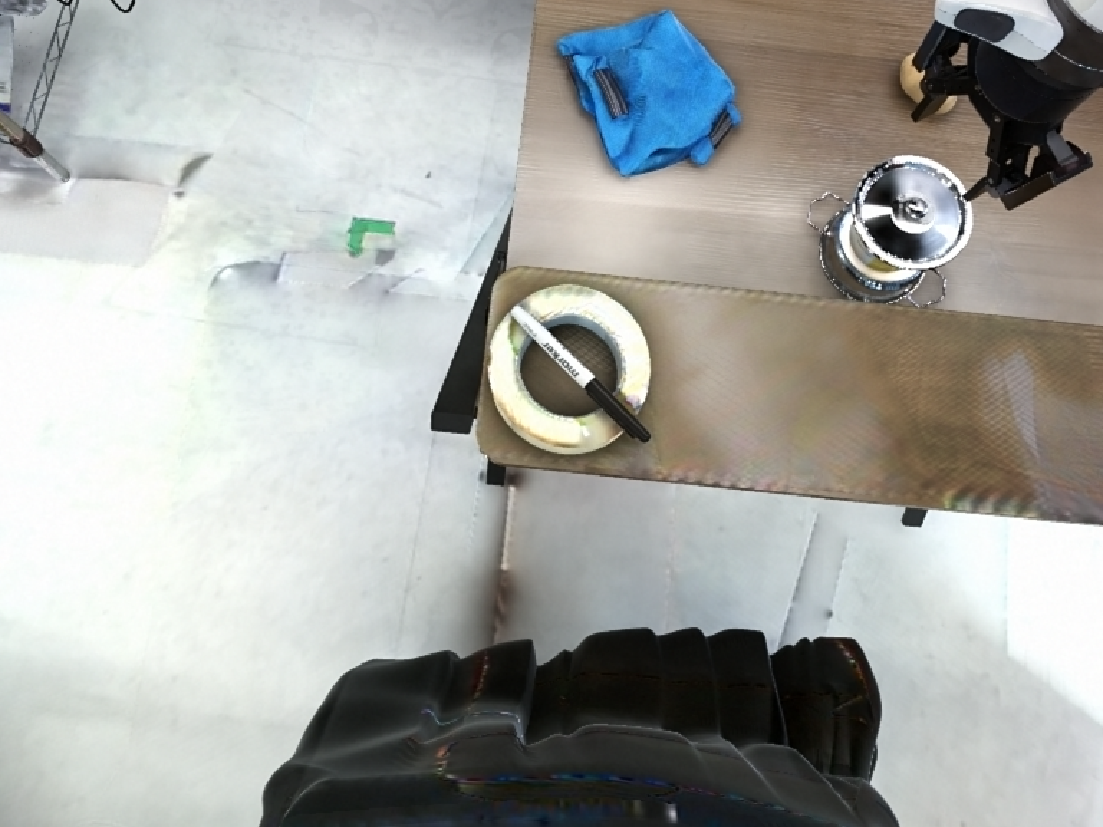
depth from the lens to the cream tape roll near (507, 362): 0.672 metres
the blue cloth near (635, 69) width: 0.121 metres
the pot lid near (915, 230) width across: 0.098 metres
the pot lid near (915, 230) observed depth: 0.761 metres
